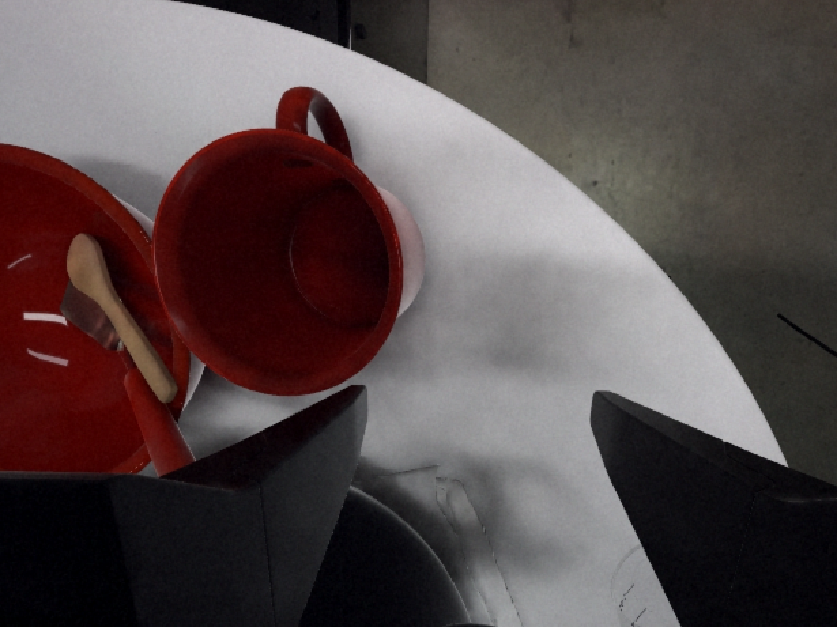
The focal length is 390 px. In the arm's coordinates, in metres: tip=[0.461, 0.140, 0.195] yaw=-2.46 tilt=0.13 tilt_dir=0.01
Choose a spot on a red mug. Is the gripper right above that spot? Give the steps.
Red mug: at (293, 252)
Going straight down, the gripper lands at: (485, 323)
Offset right in the picture ≈ -0.106 m
Offset up in the picture ≈ 0.034 m
Picture right, in the arm's axes = (cos(yaw), sin(yaw)) = (cos(-2.46), sin(-2.46)) = (-0.777, -0.630)
Picture up, in the arm's axes = (-sin(yaw), cos(yaw)) = (0.630, -0.777)
Move = offset right × picture right + offset up × picture up = -0.106 × (-0.777, -0.630) + 0.034 × (0.630, -0.777) = (0.104, 0.040) m
New position = tip + move = (0.461, 0.140) + (0.104, 0.040) = (0.565, 0.180) m
Length of the move = √(0.104² + 0.040²) = 0.111 m
Lined up (within 0.02 m)? 0.111 ≥ 0.02, so no
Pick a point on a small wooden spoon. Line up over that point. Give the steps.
Small wooden spoon: at (100, 289)
Going straight down, the gripper lands at: (485, 323)
Offset right in the picture ≈ -0.191 m
Offset up in the picture ≈ 0.016 m
Picture right, in the arm's axes = (cos(yaw), sin(yaw)) = (cos(-2.46), sin(-2.46)) = (-0.777, -0.630)
Picture up, in the arm's axes = (-sin(yaw), cos(yaw)) = (0.630, -0.777)
Move = offset right × picture right + offset up × picture up = -0.191 × (-0.777, -0.630) + 0.016 × (0.630, -0.777) = (0.158, 0.108) m
New position = tip + move = (0.461, 0.140) + (0.158, 0.108) = (0.619, 0.248) m
Length of the move = √(0.158² + 0.108²) = 0.191 m
Lined up already (within 0.02 m)? 0.191 ≥ 0.02, so no
